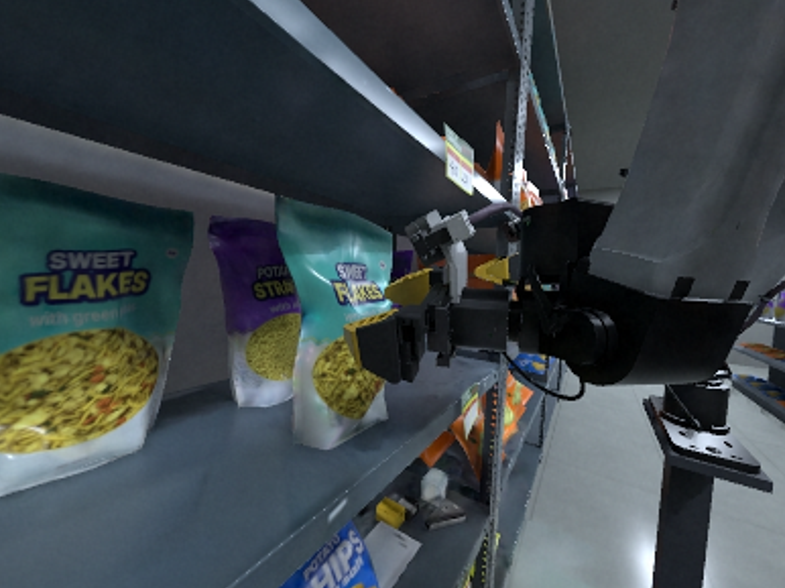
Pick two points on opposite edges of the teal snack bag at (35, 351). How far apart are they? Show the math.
Physical size ≈ 28.5 cm
Endpoints: (10, 492), (66, 185)
Size in pixels = √((66 − 10)² + (492 − 185)²) = 312 px
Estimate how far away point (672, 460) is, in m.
0.348
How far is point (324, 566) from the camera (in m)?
0.447
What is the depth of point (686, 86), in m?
0.150
